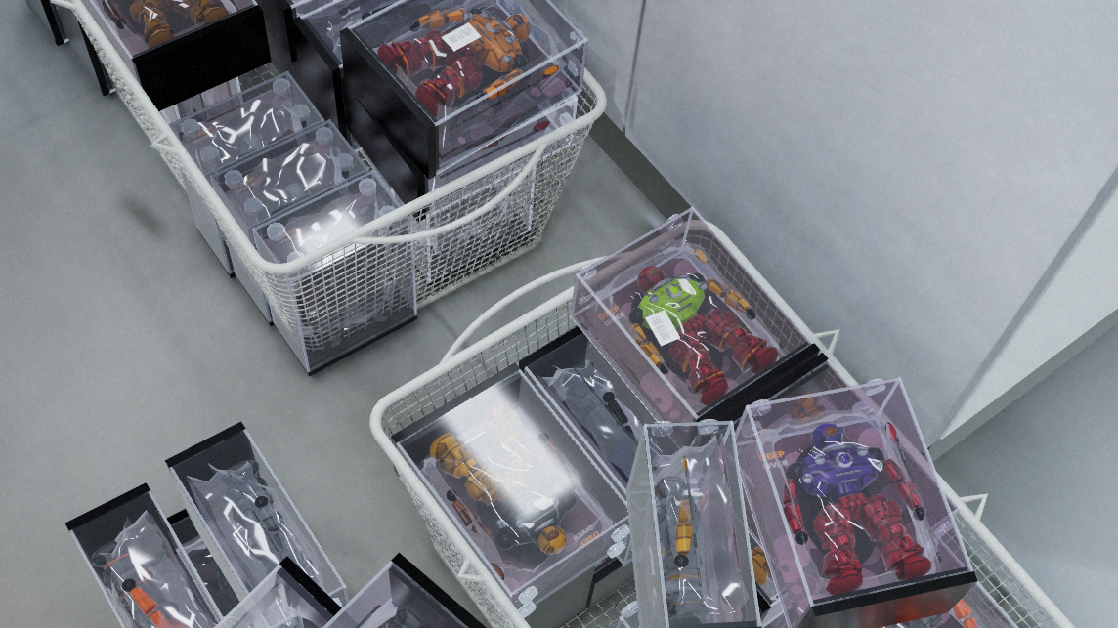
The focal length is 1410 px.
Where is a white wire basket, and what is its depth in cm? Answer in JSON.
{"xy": [433, 520], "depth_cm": 79.3}
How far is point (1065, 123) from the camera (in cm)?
60.5
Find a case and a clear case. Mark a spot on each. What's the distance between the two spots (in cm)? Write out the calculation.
Case: at (519, 68), depth ≈ 80.6 cm
Clear case: at (888, 506), depth ≈ 69.4 cm
Difference in the image plane ≈ 31.3 cm
Depth difference = 80.6 - 69.4 = 11.2 cm
Total distance = √(difference in the image plane² + depth difference²) = √(31.3² + 11.2²) = 33.2 cm
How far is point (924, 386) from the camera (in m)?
0.81
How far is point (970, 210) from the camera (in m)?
0.69
